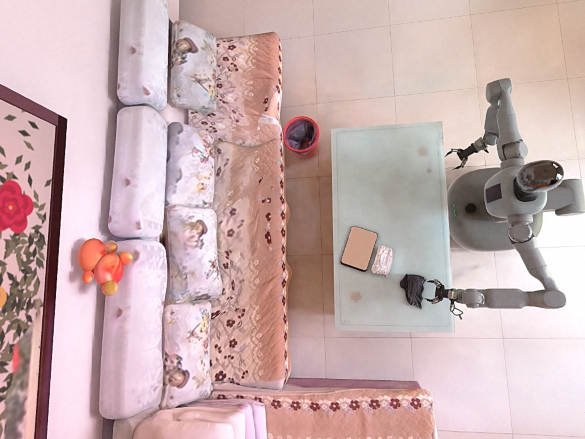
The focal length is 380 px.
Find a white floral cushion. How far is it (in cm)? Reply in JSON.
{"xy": [183, 222], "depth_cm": 237.7}
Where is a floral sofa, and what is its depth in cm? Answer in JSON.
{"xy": [255, 222], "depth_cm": 254.4}
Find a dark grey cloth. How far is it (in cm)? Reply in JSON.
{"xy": [409, 284], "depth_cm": 226.0}
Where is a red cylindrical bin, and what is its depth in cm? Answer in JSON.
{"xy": [300, 128], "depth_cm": 273.2}
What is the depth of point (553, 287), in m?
1.840
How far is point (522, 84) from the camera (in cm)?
275.7
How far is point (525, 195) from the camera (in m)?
1.841
